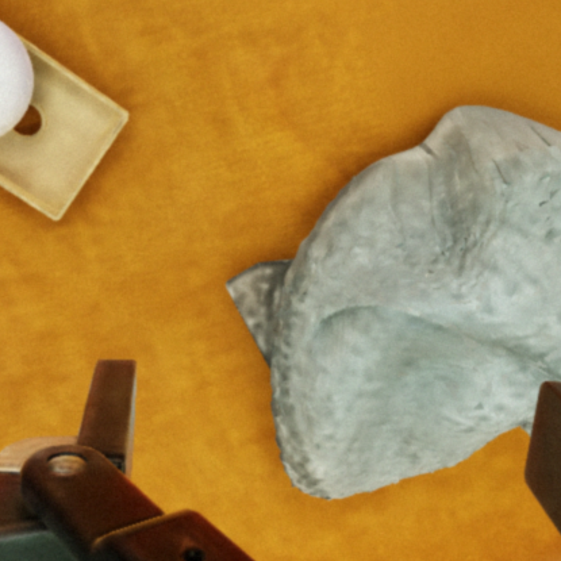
[request] What move in the gripper's own frame would carry the fingertips to the spot at pixel (x=14, y=149)? (in metres)
[reply] Left: 0.079 meters; up: 0.032 meters; forward: 0.111 meters
[request] Should you shift left or right to be lined up with the spot at pixel (x=330, y=60)?
[reply] Right
[request] how far till the fingertips are even with the spot at pixel (x=330, y=60)
(in metres)
[reply] 0.120 meters
[request] Up or down, in the image from the gripper's camera, to point the fingers at the spot at pixel (x=330, y=60)?
[reply] Up
